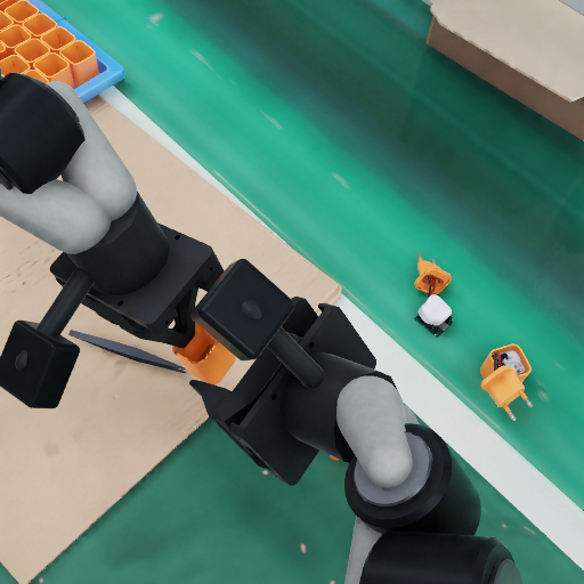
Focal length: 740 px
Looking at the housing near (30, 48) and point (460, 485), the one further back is the housing near (30, 48).
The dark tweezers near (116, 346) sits 68.0cm from the camera.
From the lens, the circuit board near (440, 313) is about 71.1cm away.
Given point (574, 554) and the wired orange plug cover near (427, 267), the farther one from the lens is the wired orange plug cover near (427, 267).
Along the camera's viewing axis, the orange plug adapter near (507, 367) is 64.9cm out.
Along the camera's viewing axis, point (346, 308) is 72.8cm out.
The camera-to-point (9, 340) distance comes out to 44.9cm.
